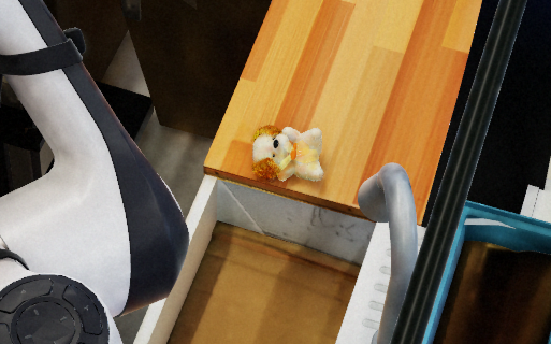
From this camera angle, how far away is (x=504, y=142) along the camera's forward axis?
1.347m

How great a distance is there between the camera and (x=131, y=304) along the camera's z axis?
103.0 centimetres

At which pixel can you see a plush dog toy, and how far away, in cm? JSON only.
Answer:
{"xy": [299, 157], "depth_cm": 147.9}

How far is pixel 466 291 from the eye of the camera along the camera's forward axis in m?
1.268

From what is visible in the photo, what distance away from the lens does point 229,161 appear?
1505 mm

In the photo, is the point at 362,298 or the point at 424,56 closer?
the point at 362,298

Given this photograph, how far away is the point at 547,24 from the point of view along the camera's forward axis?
1228 millimetres

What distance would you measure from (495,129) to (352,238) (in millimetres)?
228

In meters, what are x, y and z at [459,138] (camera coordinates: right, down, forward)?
(0.097, -0.018, 0.901)

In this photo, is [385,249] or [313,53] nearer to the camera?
[385,249]

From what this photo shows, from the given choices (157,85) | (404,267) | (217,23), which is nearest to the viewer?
(404,267)

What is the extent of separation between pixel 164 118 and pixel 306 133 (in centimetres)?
76.7

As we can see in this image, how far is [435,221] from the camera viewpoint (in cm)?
86.6

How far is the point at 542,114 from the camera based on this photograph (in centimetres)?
130.7

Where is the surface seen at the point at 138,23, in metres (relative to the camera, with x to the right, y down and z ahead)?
(-0.162, -0.175, 2.017)

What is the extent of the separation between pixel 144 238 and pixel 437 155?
55.6 centimetres

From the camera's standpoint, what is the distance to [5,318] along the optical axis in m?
0.918

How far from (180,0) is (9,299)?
1.046 m
